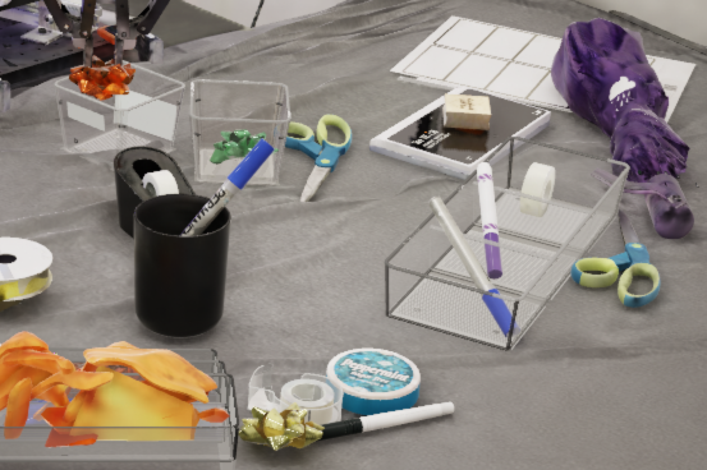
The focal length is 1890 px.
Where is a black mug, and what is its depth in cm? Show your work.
Pixel: (178, 271)
Endpoints: (182, 194), (182, 338)
Apparent size = 338 − 194 = 144 px
Actual size ≈ 12.8 cm
Distance = focal length × actual size / apparent size = 1890 × 12.8 / 144 = 168.0 cm
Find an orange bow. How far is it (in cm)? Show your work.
Pixel: (111, 75)
Endpoints: (70, 70), (127, 84)
Apparent size = √((127 − 70)² + (84 − 70)²) = 59 px
Actual size ≈ 5.8 cm
Distance = focal length × actual size / apparent size = 1890 × 5.8 / 59 = 185.8 cm
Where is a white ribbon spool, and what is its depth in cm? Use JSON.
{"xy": [26, 263], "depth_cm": 165.4}
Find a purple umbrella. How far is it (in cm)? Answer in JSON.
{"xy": [607, 58], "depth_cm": 209.7}
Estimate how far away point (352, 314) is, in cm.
169.8
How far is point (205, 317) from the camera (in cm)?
162.8
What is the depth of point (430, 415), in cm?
154.3
